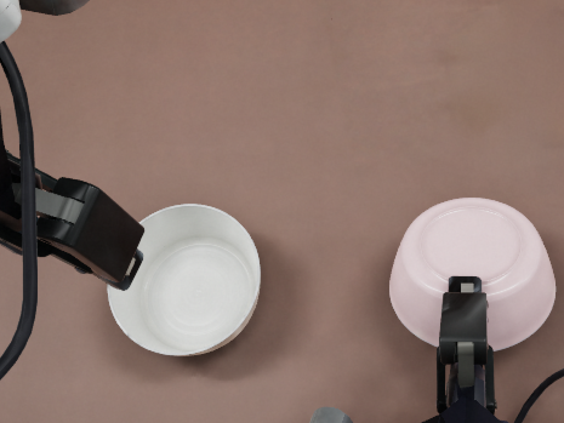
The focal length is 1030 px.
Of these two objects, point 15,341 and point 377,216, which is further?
point 377,216

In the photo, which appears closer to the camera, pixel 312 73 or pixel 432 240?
pixel 432 240

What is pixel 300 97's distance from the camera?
2.834ft

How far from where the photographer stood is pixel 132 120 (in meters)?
0.887

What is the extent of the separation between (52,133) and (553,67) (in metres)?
0.426

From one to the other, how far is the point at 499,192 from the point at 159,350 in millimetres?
288

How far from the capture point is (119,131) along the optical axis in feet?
2.904

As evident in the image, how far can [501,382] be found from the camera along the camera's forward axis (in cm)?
74.9

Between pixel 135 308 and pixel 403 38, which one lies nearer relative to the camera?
pixel 135 308

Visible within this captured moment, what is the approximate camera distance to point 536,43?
84.1cm

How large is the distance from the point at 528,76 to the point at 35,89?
426mm

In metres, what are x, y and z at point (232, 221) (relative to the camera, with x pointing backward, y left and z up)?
(-0.784, 0.038, -0.007)

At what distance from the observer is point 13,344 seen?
0.397 metres

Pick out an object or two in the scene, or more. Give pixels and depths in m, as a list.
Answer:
- white bowl (205, 298): 0.811 m

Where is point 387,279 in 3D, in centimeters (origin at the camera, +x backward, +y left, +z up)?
(-79.3, -8.1, -5.2)

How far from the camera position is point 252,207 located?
836 millimetres

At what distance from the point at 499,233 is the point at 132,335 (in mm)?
279

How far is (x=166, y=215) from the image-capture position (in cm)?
80.1
